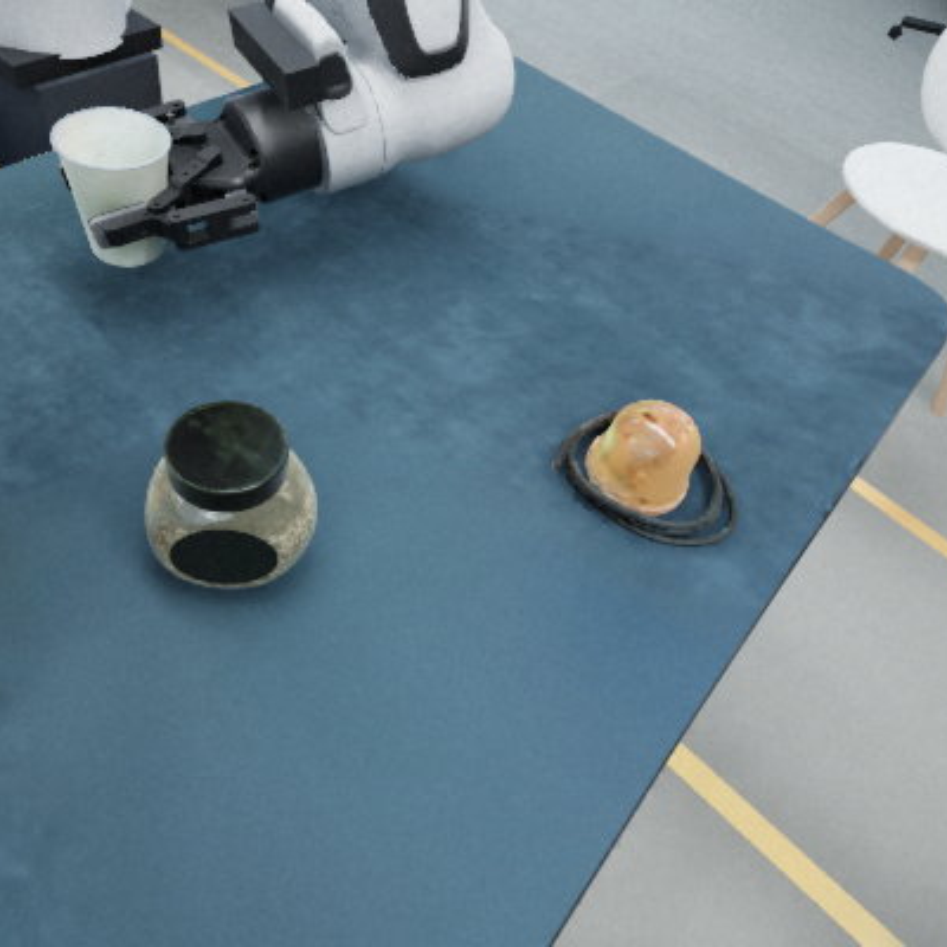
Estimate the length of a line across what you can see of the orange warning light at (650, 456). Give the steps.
Physical span ≈ 6.6 cm
Opposite edges: (603, 433), (688, 475)
Apparent span = √((688 - 603)² + (475 - 433)²) = 95 px
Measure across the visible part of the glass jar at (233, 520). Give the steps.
Physical span ≈ 9.2 cm
Opposite edges: (147, 526), (317, 516)
Apparent span = √((317 - 147)² + (526 - 516)²) = 170 px
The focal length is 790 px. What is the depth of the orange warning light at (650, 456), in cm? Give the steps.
Depth = focal length · physical span / apparent span = 790 · 6.6 / 95 = 54.9 cm
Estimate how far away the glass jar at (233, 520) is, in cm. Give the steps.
Depth = focal length · physical span / apparent span = 790 · 9.2 / 170 = 42.8 cm
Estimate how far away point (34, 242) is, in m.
0.632
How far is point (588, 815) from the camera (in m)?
0.430
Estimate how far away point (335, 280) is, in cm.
66.8
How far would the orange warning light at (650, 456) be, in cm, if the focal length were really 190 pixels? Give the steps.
Depth = focal length · physical span / apparent span = 190 · 6.6 / 95 = 13.2 cm
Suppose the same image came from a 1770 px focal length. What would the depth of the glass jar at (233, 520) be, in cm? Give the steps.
Depth = focal length · physical span / apparent span = 1770 · 9.2 / 170 = 95.8 cm
